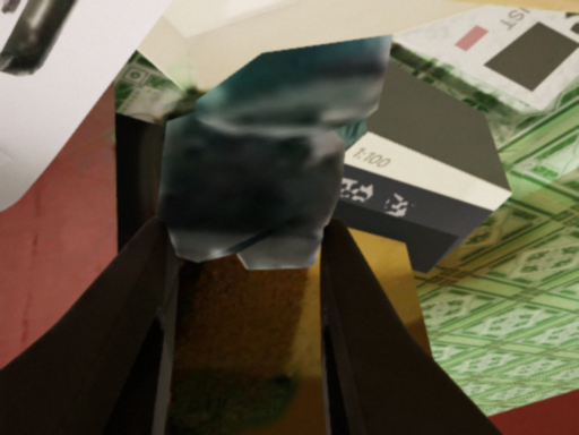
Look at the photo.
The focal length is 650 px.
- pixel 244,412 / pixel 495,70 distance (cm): 50
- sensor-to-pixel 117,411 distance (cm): 10
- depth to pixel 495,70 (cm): 80
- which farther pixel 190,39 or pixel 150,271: pixel 190,39
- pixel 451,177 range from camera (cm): 72
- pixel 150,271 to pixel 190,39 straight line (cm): 59
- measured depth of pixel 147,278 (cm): 9
